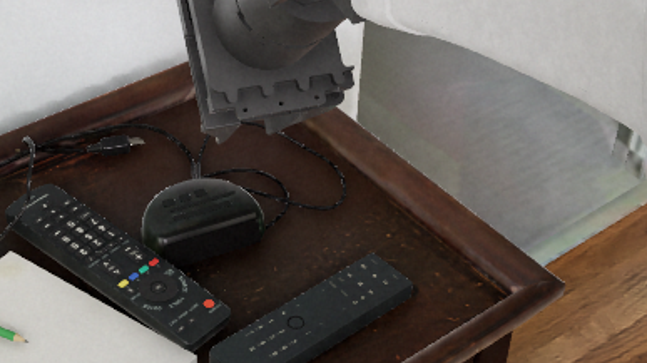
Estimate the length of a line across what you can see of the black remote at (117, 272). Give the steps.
Physical span ≈ 5.2 cm
Opposite edges: (103, 294), (139, 242)
Span in pixels = √((139 - 103)² + (294 - 242)²) = 63 px
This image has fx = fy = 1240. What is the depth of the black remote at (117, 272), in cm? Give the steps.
Depth = focal length · physical span / span in pixels = 1240 · 5.2 / 63 = 102.3 cm
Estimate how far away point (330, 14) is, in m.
0.562
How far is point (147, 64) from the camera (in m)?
1.219
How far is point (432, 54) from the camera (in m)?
2.444
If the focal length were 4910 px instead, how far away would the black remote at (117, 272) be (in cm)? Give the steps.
Depth = focal length · physical span / span in pixels = 4910 · 5.2 / 63 = 405.3 cm
